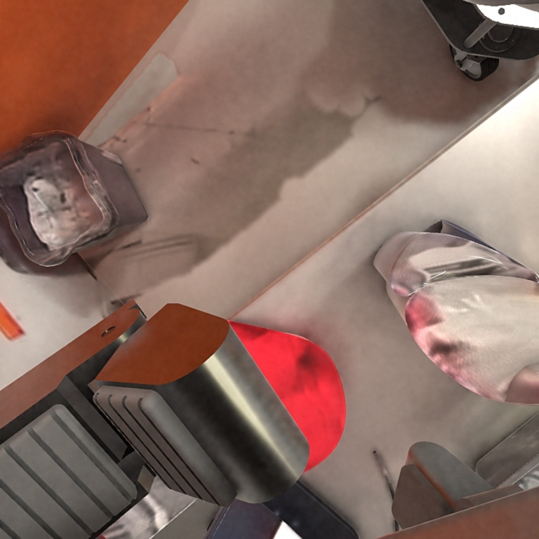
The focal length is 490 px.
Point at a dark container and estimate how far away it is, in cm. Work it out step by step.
Location: (50, 206)
Opposite edges: (34, 133), (92, 247)
Size in the image = √((92 - 34)² + (247 - 133)²) = 128 px
Physical size ≈ 29.8 cm
Depth = focal length × physical size / size in the image = 490 × 29.8 / 128 = 114.1 cm
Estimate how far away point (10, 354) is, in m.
0.90
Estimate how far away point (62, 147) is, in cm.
110.2
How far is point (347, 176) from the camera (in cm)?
135.4
